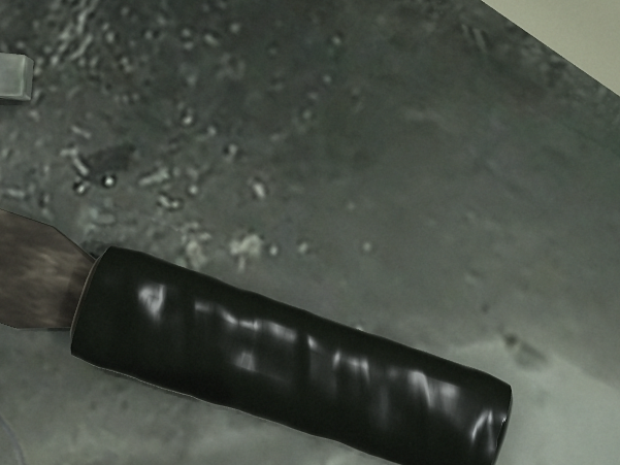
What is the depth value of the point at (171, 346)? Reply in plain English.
14.5 cm, roughly.
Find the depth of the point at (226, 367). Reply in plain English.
14.4 cm from the camera.
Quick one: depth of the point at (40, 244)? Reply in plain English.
15.9 cm or so.
